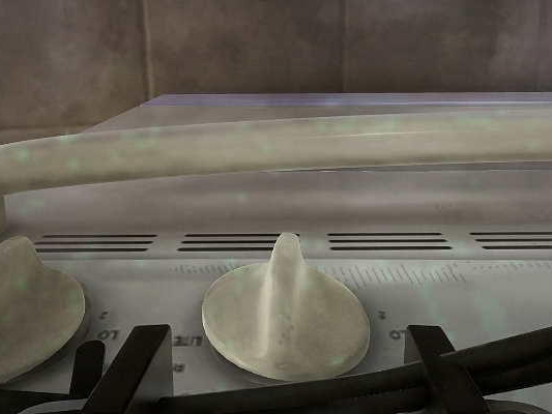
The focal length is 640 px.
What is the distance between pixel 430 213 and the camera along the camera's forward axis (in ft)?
1.00

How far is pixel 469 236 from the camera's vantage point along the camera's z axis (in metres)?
0.27

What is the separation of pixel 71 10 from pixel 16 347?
0.91 m

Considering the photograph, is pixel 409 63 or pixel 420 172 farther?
pixel 409 63

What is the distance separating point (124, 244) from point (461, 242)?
13.7 centimetres

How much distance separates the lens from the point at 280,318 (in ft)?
0.56

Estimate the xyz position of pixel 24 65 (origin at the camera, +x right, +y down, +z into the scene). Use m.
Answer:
(-0.393, -0.221, 1.016)

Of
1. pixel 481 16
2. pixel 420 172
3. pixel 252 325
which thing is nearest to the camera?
pixel 252 325

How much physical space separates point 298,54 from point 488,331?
84.4 cm

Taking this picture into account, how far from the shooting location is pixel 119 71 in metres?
1.01

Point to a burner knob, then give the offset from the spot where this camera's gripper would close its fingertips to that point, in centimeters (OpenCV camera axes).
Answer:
[243, 319], offset (-1.2, 0.0, 5.6)

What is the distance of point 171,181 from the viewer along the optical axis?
0.38 meters

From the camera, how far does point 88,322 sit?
20.8 cm

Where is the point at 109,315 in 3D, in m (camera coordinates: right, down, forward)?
(-0.055, 0.036, 0.216)

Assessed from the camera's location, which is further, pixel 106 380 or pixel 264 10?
pixel 264 10

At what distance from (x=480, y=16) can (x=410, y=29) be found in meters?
0.11

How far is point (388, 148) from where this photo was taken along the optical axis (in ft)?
0.83

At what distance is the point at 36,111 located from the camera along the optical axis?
1.03 metres
